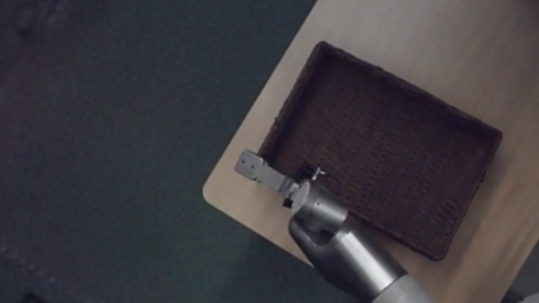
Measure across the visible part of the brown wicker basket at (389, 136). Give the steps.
Real size ~ 40.0 cm
Edge pixels: (285, 100), (472, 199)
Size in pixels = sqrt((472 - 285)**2 + (199 - 100)**2) = 212 px
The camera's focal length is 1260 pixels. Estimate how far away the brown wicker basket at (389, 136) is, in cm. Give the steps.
Depth = focal length * real size / size in pixels = 1260 * 40.0 / 212 = 237.7 cm
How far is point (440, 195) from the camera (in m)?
2.39
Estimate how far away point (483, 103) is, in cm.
240.1
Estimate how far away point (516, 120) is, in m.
2.40
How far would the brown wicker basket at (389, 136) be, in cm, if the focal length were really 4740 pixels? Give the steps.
Depth = focal length * real size / size in pixels = 4740 * 40.0 / 212 = 894.3 cm
